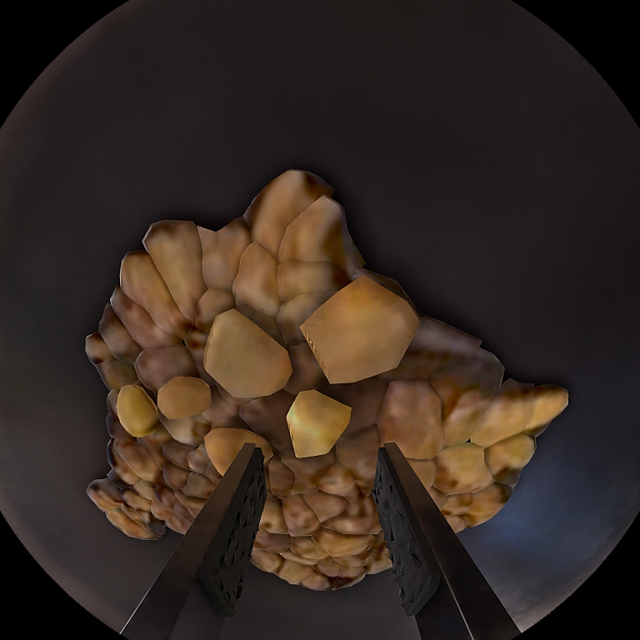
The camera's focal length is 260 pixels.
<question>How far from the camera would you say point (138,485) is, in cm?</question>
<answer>Around 13.1 cm</answer>
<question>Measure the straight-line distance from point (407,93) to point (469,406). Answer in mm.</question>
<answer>Around 138 mm</answer>
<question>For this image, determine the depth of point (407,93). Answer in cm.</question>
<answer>Around 5.9 cm</answer>
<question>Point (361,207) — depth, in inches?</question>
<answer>Around 3.7 in</answer>
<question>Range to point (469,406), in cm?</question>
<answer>Around 11.0 cm</answer>
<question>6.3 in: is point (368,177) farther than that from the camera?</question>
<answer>No</answer>
